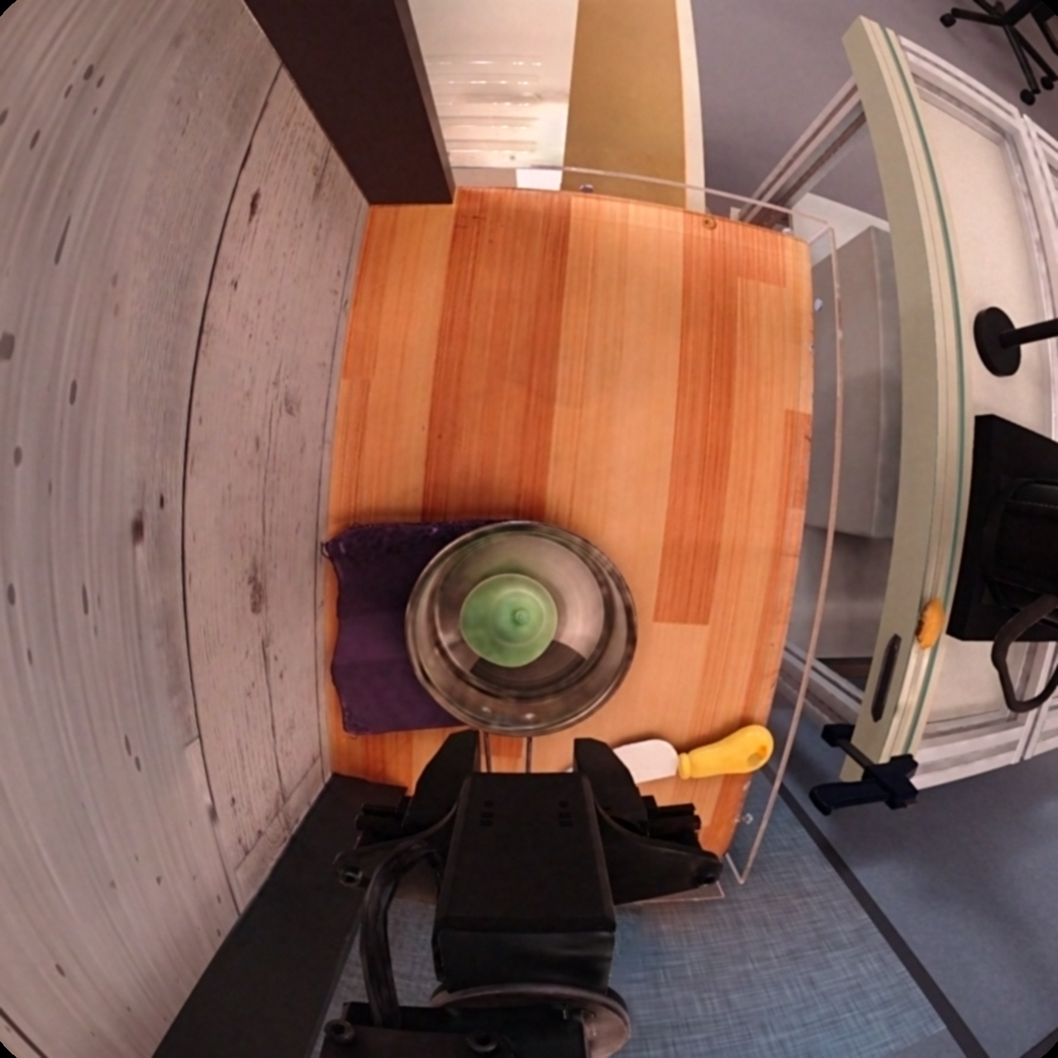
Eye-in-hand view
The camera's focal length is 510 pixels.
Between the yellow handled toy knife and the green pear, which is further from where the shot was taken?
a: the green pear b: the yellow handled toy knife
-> b
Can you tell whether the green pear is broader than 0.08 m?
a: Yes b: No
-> b
